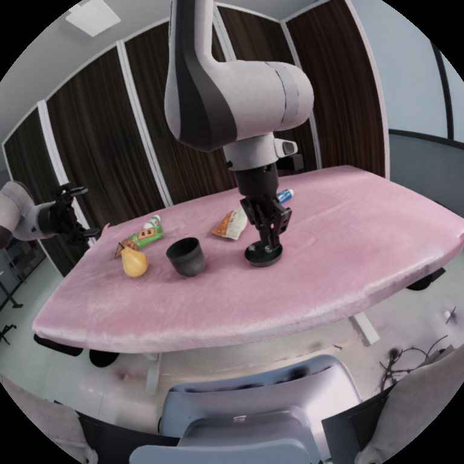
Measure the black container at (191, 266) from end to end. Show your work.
Real span ≈ 7.0 cm
Opposite edges: (172, 265), (202, 250)
Span in the image = √((202 − 172)² + (265 − 250)²) = 34 px
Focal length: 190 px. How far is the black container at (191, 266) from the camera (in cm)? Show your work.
Depth = focal length × real span ÷ span in the image = 190 × 7.0 ÷ 34 = 39.1 cm
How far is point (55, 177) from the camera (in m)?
0.808
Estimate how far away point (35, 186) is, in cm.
78.7
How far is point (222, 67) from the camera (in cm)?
12.7
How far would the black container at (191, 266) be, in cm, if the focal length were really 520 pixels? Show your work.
Depth = focal length × real span ÷ span in the image = 520 × 7.0 ÷ 34 = 107.1 cm
